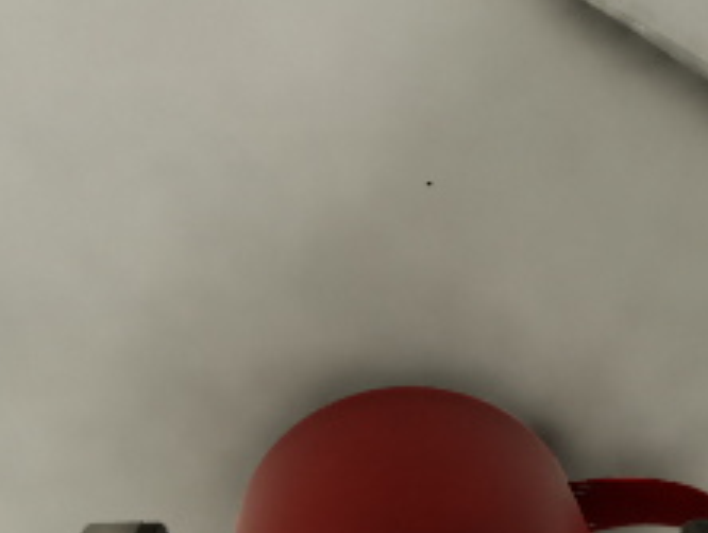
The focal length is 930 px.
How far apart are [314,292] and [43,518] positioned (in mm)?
87

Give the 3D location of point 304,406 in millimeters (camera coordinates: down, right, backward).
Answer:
(32, -11, -217)

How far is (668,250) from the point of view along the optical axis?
0.671ft

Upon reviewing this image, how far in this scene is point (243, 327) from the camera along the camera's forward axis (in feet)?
0.693

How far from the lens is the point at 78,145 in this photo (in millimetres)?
199

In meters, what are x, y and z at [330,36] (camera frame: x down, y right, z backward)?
(-0.048, -0.005, -0.191)

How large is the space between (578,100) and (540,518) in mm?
85

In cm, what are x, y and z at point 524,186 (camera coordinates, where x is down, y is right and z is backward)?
(-1.7, 3.7, -20.0)

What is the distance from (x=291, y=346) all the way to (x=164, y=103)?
61mm

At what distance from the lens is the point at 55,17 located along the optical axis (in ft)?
0.625

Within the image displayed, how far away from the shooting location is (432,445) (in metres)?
0.183

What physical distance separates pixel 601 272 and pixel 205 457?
0.101 m

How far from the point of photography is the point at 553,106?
0.640ft

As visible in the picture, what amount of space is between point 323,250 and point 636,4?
83 millimetres

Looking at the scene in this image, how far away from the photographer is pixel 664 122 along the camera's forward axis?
19.6cm

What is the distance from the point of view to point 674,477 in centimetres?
22.2

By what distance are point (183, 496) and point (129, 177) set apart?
0.256 ft

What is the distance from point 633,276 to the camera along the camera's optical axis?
206 mm
